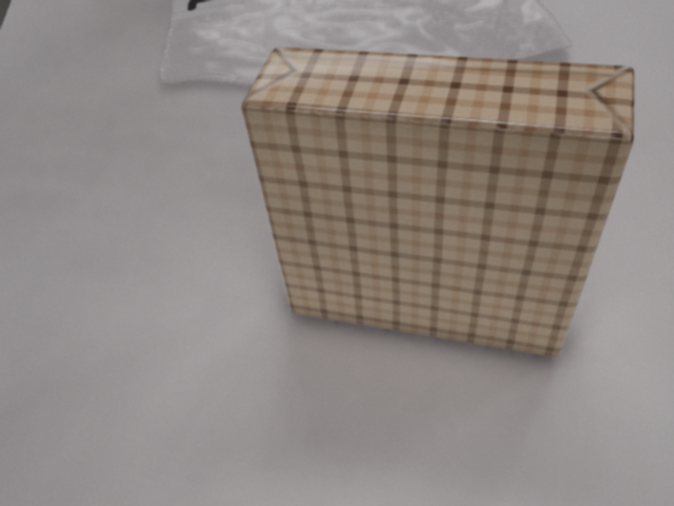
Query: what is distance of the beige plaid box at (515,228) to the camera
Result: I'd say 188mm.
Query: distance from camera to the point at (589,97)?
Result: Around 167mm.
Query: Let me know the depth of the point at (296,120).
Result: Somewhere near 176mm.
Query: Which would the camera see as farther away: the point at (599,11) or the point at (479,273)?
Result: The point at (599,11) lies farther out.
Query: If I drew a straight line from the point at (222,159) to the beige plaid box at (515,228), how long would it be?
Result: About 175mm apart.
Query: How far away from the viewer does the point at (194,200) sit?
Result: It's roughly 304mm from the lens.
